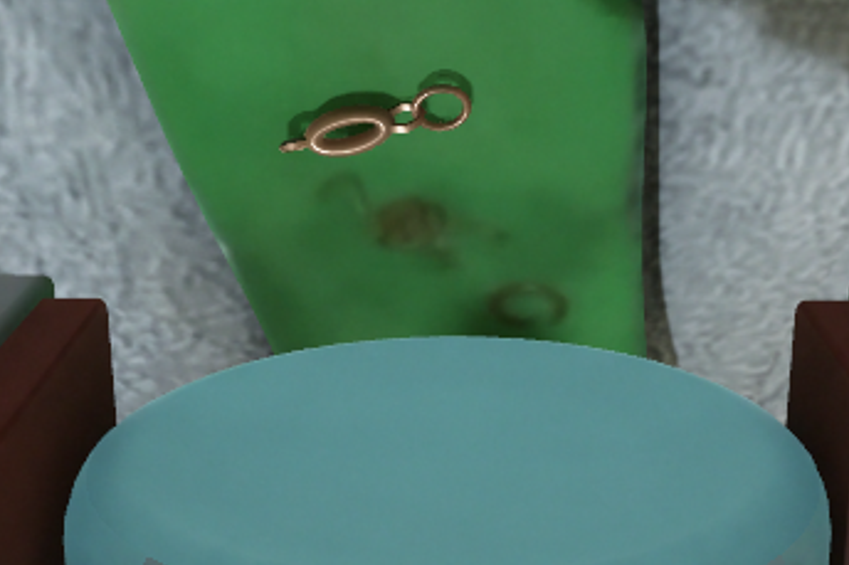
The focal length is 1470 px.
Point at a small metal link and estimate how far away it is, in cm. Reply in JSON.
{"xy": [339, 144], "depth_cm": 11.6}
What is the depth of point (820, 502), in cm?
6.5
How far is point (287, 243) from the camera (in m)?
0.126
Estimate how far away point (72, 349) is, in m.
0.067
